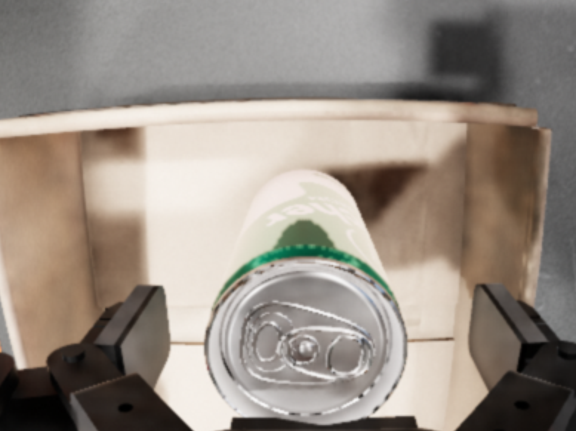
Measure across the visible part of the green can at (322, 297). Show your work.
Real size ≈ 4.3 cm
Edge pixels: (216, 297), (395, 297)
Size in pixels = 395 − 216 = 179 px
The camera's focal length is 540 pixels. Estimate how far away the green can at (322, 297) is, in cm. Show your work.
Depth = focal length × real size ÷ size in pixels = 540 × 4.3 ÷ 179 = 13.0 cm
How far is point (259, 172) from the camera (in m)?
0.25
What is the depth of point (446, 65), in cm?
24.3
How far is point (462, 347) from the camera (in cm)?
25.7
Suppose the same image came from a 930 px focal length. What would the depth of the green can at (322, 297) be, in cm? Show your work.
Depth = focal length × real size ÷ size in pixels = 930 × 4.3 ÷ 179 = 22.3 cm
